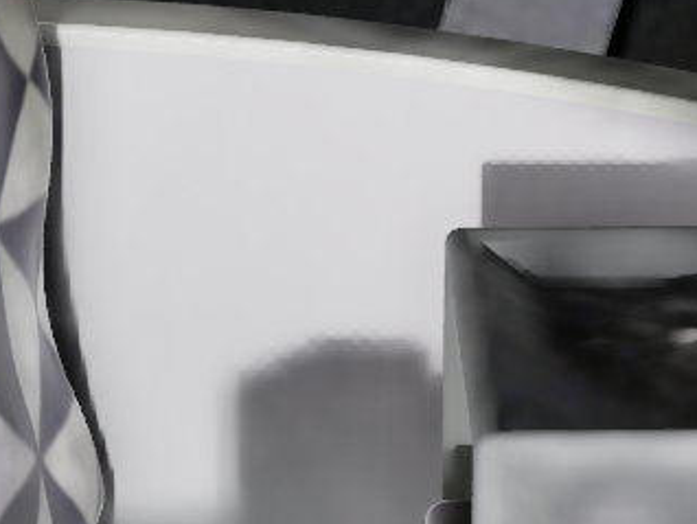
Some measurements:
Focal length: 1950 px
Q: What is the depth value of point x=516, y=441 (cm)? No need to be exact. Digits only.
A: 13
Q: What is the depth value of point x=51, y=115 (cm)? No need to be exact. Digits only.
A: 21
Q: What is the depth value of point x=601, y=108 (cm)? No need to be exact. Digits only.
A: 21
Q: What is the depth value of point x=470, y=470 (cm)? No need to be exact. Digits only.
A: 18
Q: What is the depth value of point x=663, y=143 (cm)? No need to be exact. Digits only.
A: 21
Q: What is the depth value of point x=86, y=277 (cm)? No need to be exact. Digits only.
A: 22
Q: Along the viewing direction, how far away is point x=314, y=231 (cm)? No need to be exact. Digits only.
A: 22
